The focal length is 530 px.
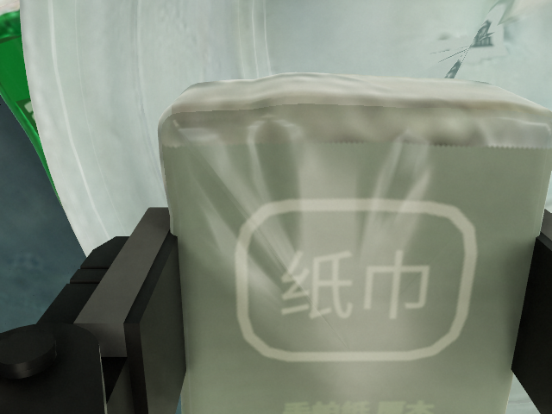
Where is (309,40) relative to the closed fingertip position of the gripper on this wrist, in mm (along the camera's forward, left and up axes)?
(114, -1, 73)

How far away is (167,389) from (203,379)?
1.4 cm

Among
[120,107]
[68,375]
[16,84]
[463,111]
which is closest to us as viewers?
[68,375]

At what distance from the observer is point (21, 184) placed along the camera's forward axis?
0.739 feet

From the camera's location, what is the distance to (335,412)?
0.084m

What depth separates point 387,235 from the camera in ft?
0.238

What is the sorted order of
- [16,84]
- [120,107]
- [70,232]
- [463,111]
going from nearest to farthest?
[463,111]
[120,107]
[16,84]
[70,232]

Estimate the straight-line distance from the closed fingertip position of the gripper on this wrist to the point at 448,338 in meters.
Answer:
0.019

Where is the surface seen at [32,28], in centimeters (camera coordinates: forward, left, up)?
(11.4, 5.2, 3.8)

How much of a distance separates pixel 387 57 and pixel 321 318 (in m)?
0.150

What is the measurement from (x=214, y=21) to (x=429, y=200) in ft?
0.461

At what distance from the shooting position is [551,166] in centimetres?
7.0

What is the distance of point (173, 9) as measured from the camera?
0.160 m

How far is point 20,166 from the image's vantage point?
0.223 metres

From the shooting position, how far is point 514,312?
0.254ft

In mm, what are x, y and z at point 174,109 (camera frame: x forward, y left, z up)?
(69, 13, 12)

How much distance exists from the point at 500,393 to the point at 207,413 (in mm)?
46

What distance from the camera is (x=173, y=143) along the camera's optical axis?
68 mm

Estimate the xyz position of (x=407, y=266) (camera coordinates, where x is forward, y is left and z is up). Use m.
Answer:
(0.074, -0.018, -0.008)

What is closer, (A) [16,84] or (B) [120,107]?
(B) [120,107]

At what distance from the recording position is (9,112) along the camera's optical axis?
0.704 ft

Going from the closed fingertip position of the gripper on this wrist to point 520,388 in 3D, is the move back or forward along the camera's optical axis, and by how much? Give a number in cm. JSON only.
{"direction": "forward", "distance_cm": 9.9}

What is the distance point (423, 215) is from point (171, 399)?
0.135 feet

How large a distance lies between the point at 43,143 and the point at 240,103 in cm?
7.4

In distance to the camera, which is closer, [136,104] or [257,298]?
[257,298]

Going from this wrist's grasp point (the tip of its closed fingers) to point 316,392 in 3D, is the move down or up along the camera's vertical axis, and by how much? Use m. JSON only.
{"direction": "down", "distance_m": 0.018}
